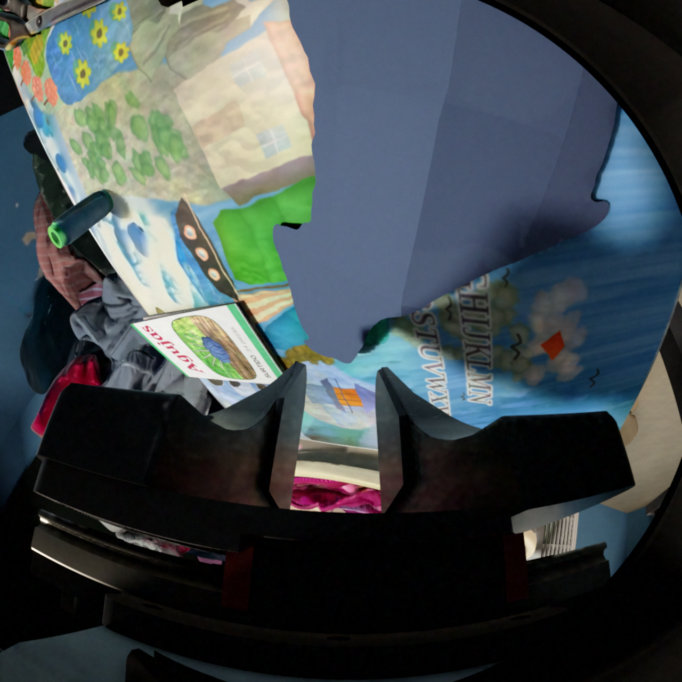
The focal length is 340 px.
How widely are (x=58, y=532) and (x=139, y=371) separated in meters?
0.55

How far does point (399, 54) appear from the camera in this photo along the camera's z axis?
0.239 ft

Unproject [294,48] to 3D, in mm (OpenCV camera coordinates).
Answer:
(-19, -117, 97)

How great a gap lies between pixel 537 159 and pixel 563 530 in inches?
27.72

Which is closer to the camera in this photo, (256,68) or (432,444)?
(432,444)

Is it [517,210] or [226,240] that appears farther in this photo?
[226,240]

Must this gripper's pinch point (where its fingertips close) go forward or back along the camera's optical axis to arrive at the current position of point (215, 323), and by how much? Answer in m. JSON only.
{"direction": "forward", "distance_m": 0.093}

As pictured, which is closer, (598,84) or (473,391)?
(598,84)

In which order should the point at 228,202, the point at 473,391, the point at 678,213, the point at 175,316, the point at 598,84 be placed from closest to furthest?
1. the point at 598,84
2. the point at 678,213
3. the point at 228,202
4. the point at 473,391
5. the point at 175,316

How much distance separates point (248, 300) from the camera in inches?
8.62

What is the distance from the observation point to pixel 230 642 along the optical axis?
20mm

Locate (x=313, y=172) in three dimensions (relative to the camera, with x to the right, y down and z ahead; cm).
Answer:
(-1.2, -7.7, 13.9)

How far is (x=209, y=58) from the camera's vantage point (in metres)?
0.11

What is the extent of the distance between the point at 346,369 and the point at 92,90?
261mm

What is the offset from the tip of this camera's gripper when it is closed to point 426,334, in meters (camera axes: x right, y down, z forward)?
(0.049, -0.013, 0.043)

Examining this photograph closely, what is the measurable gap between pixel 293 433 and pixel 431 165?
103 mm

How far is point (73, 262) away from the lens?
0.53 metres

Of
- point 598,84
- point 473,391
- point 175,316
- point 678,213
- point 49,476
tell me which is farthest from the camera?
point 175,316

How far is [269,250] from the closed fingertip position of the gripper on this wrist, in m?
0.08

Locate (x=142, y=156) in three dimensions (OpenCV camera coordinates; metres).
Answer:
(-0.119, -0.111, 0.156)

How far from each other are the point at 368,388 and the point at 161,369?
411 millimetres

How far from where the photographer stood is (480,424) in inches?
9.19

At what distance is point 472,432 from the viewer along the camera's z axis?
0.231 ft

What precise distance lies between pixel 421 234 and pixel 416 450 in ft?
0.24

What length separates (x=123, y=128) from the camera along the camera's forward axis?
0.468 ft

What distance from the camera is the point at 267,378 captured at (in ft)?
0.89

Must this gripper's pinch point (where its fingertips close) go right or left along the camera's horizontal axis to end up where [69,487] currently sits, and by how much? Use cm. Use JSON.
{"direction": "left", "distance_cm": 3.2}
